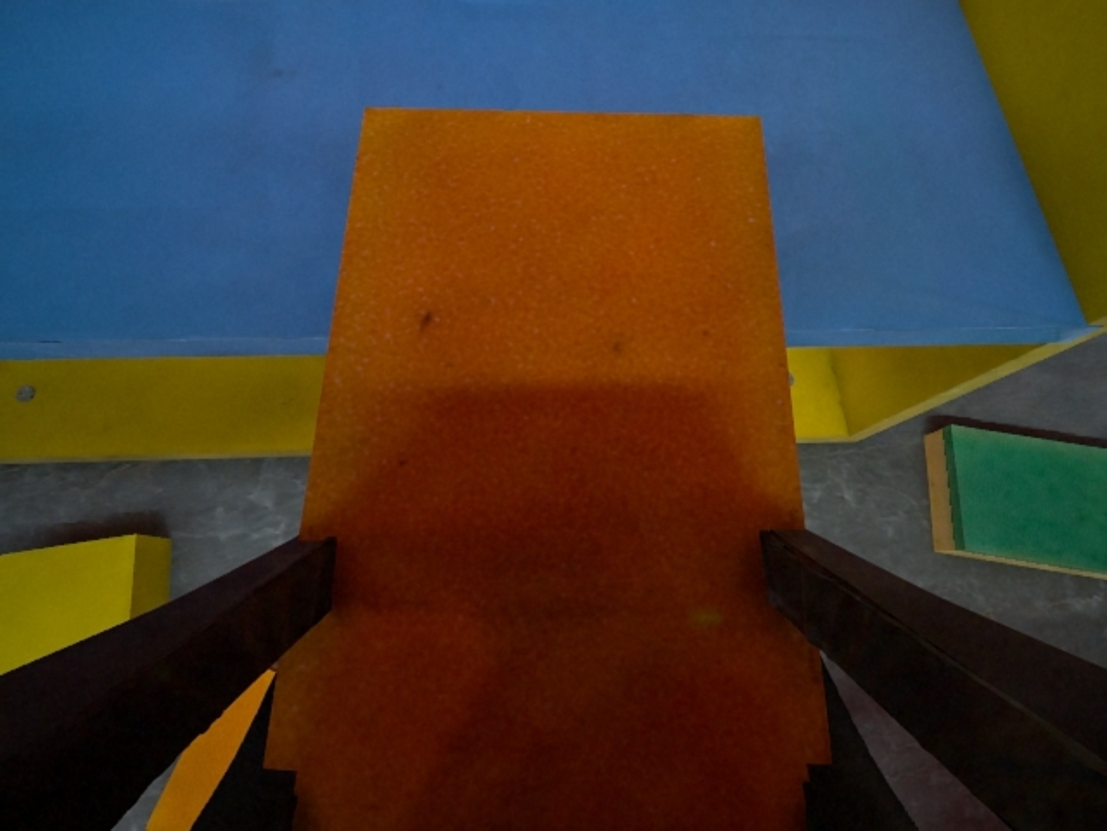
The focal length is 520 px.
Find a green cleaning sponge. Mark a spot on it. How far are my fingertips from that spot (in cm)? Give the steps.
Where the fingertips would meet: pixel (550, 545), depth ≈ 8.5 cm
Green cleaning sponge: pixel (1064, 516), depth ≈ 27.4 cm
Ahead = object depth − fingertip depth = 27.4 − 8.5 = 18.9 cm
Right of the fingertips ≈ 27.1 cm
Down from the fingertips ≈ 3.2 cm
Straight-line distance = √(ahead² + right² + down²) = √(18.9² + 27.1² + 3.2²) = 33.2 cm
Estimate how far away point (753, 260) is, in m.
0.081
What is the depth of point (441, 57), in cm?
19.4
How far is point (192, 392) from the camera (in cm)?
28.6
